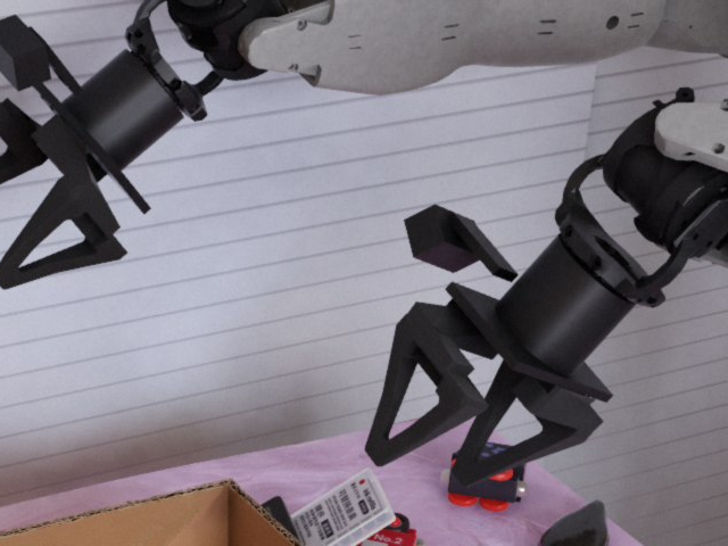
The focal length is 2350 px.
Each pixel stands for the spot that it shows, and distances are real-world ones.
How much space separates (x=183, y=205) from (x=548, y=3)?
0.324m

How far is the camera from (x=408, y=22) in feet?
4.935

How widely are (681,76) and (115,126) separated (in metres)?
0.666

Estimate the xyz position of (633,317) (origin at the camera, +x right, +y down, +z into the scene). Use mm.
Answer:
(234, 39, 2048)

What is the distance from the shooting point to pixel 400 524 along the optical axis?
4.834 feet

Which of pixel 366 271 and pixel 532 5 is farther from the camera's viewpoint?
pixel 366 271

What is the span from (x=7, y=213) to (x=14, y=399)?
149 mm

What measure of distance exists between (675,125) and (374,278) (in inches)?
25.03

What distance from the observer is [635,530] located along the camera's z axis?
7.092 ft

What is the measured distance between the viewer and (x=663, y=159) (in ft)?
4.064

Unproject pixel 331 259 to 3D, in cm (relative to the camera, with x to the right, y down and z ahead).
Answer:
(-2.5, -1.0, 180.9)

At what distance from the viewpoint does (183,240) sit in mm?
1727

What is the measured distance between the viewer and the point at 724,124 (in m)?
1.227

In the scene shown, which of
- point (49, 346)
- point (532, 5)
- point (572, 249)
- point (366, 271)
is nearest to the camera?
point (572, 249)

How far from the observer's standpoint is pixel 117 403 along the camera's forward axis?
175.5 centimetres

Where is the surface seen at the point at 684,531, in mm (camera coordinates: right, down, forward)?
(299, 242, 2199)

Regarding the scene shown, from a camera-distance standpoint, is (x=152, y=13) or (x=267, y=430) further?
(x=267, y=430)

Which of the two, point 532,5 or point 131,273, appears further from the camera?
point 131,273

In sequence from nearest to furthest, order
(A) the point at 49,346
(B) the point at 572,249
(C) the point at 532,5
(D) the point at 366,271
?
(B) the point at 572,249 < (C) the point at 532,5 < (A) the point at 49,346 < (D) the point at 366,271

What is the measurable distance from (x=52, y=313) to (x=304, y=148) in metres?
0.225

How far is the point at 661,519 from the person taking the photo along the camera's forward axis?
2.175 metres

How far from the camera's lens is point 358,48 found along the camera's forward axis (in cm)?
149.4

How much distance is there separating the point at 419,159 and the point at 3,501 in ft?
1.340
